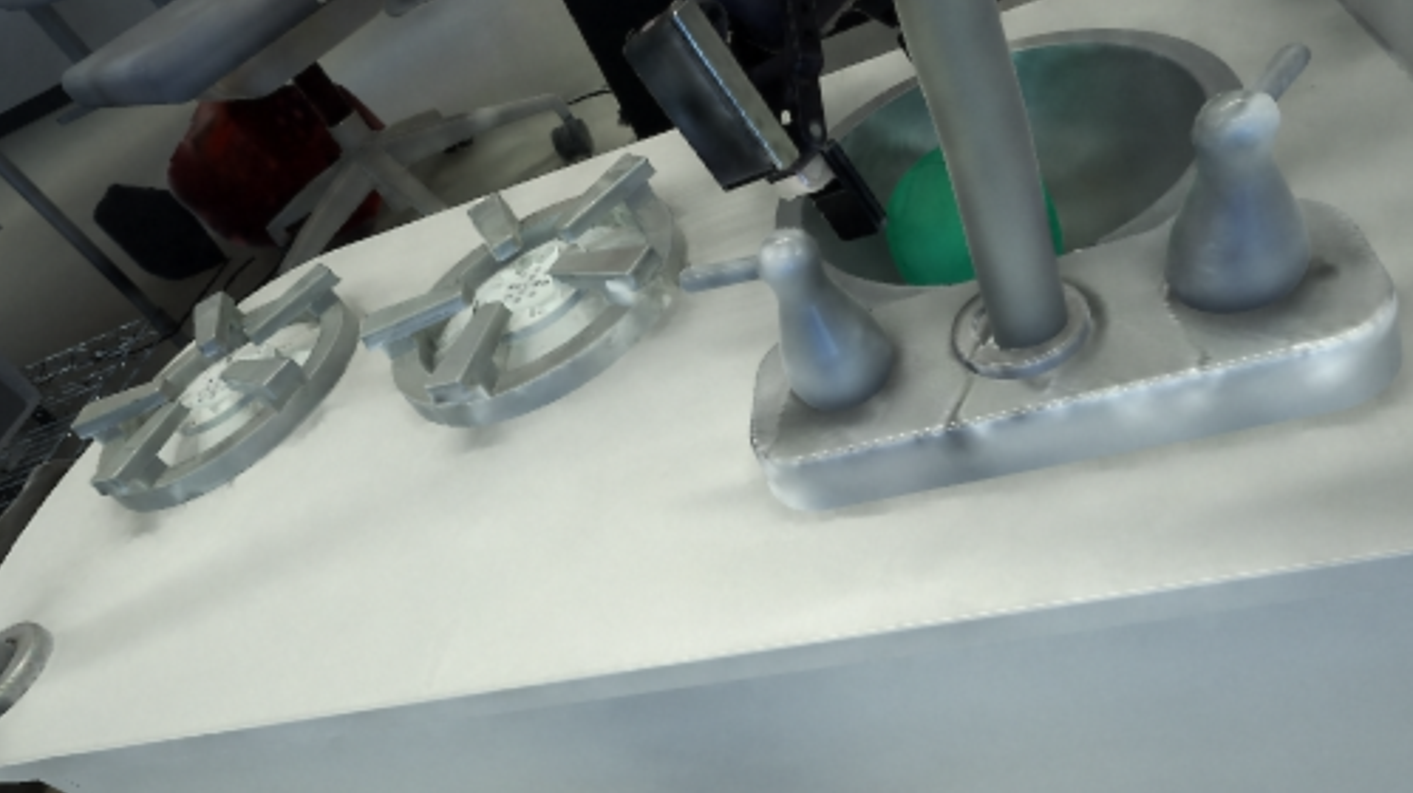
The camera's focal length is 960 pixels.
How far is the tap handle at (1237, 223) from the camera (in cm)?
21.9
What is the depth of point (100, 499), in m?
0.436
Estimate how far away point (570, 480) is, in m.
0.308
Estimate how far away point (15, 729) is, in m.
0.333
